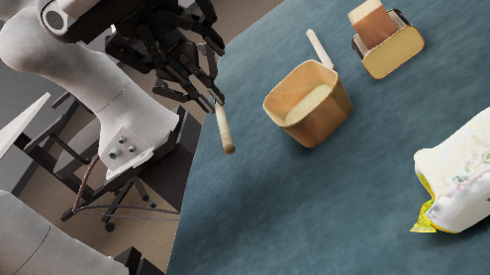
d(the wooden drumstick at 221,120, the tan container at 293,104): 13.1 cm
required jaw opening for the light orange block: 5.0 cm
the tan container at 293,104 camera range: 92.0 cm
